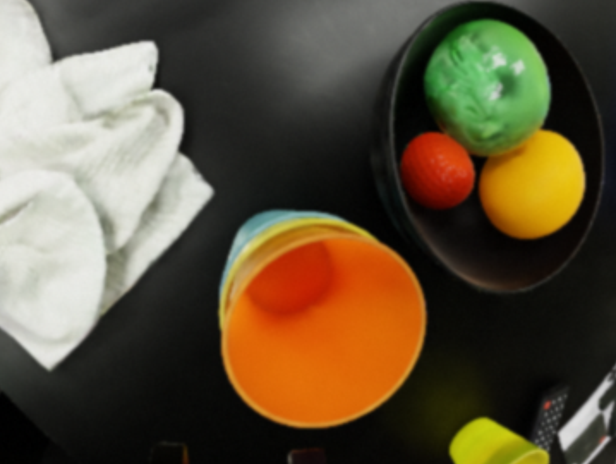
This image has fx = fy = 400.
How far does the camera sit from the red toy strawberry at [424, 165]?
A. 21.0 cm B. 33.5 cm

A. 21.0 cm

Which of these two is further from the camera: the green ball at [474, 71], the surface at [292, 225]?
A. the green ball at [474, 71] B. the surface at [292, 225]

A. the green ball at [474, 71]

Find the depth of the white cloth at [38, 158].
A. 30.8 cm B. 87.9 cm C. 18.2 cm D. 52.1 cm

C. 18.2 cm

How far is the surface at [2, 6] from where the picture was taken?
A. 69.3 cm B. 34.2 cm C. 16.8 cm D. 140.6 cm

C. 16.8 cm

